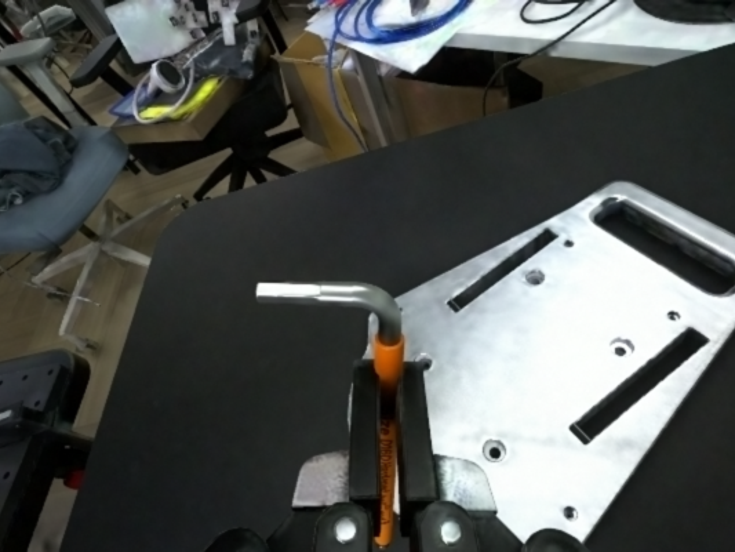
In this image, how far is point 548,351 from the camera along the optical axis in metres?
0.27

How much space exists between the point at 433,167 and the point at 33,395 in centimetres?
43.2

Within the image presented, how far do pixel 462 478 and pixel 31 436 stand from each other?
42.0 centimetres

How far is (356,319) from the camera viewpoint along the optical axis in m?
0.35

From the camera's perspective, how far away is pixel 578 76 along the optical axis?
5.204 ft

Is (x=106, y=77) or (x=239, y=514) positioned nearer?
(x=239, y=514)

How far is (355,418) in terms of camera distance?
10.1cm

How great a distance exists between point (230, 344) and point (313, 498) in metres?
0.30

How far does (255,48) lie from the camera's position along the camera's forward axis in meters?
1.22

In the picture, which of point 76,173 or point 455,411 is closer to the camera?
point 455,411

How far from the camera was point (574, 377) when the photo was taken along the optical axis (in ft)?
0.83

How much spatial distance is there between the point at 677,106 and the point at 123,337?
5.511 ft

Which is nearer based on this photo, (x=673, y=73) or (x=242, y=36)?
(x=673, y=73)

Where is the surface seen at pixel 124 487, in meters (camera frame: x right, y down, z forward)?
(-0.185, 0.161, 0.327)

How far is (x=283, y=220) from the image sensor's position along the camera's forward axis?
1.471 feet

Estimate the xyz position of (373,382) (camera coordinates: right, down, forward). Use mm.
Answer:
(2, 28, 109)

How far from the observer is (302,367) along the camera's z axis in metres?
0.34
